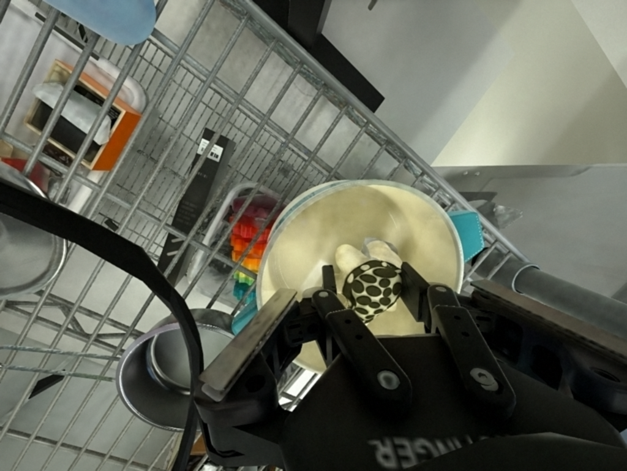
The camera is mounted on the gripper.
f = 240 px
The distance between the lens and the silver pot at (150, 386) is 19 centimetres.
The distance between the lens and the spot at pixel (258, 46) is 75 centimetres.
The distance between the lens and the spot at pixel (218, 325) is 17 centimetres.
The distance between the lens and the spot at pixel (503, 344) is 11 centimetres.
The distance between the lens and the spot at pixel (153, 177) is 16 centimetres.
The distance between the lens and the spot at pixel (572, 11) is 87 centimetres.
